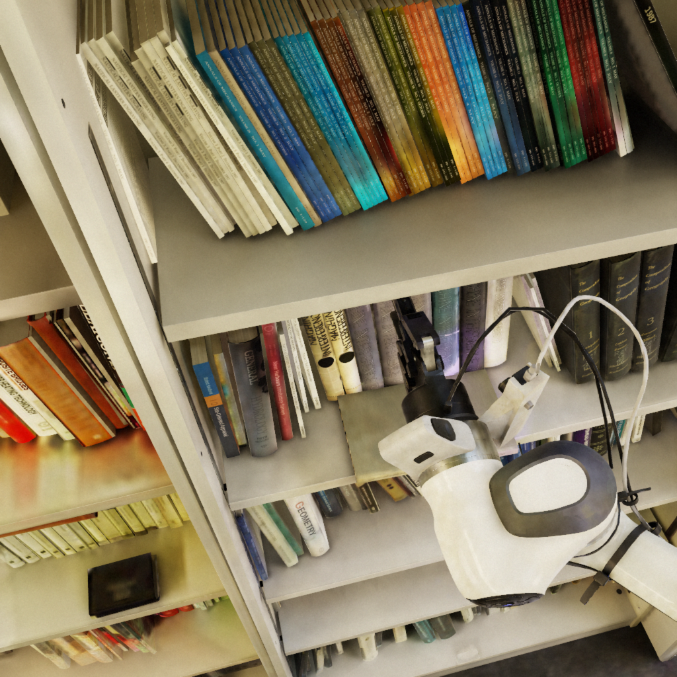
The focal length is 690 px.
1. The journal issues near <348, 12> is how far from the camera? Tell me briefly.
I'd estimate 633 millimeters.
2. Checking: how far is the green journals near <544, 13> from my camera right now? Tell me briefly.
The camera is 676 millimeters from the green journals near <544, 13>.
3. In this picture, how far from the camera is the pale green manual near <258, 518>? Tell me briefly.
Close to 1156 millimeters.
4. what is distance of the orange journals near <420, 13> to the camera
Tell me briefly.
Somewhere near 655 millimeters.
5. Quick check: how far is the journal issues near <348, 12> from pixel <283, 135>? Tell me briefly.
Approximately 129 millimeters.
